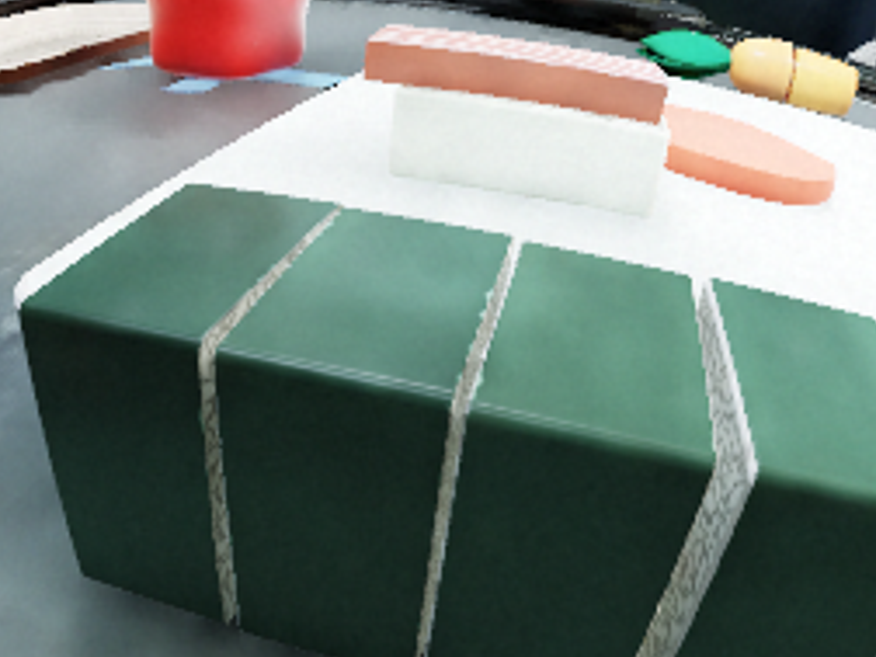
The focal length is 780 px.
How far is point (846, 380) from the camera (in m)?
0.069
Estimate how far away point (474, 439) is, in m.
0.060
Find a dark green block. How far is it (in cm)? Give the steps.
Position in the image: (606, 467)
Edges: (455, 461), (701, 510)
Apparent size = sqrt((701 - 455)^2 + (510 - 461)^2) = 251 px
True size: about 2.0 cm
Distance from the camera = focal length * true size / apparent size = 780 * 2.0 / 251 = 6.2 cm
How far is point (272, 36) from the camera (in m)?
0.301
